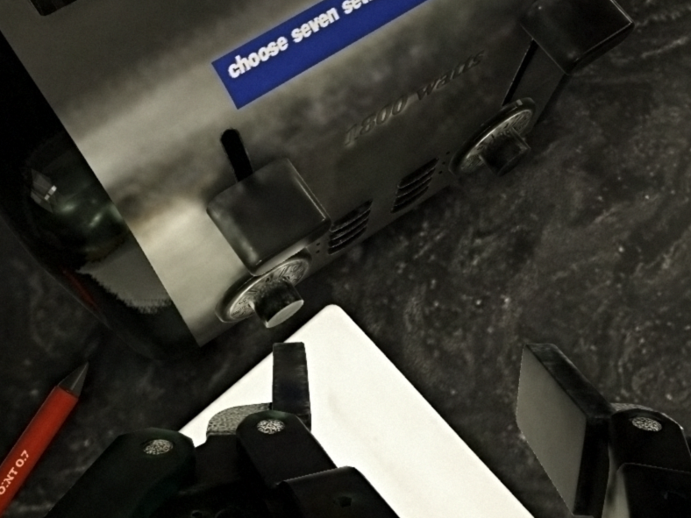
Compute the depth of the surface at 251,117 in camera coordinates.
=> Roughly 22.2 cm
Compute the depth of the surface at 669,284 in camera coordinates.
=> Roughly 39.9 cm
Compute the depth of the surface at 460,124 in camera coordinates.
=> Roughly 32.5 cm
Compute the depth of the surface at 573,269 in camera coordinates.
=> Roughly 39.9 cm
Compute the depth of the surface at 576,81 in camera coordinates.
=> Roughly 44.3 cm
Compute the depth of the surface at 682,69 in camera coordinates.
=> Roughly 45.0 cm
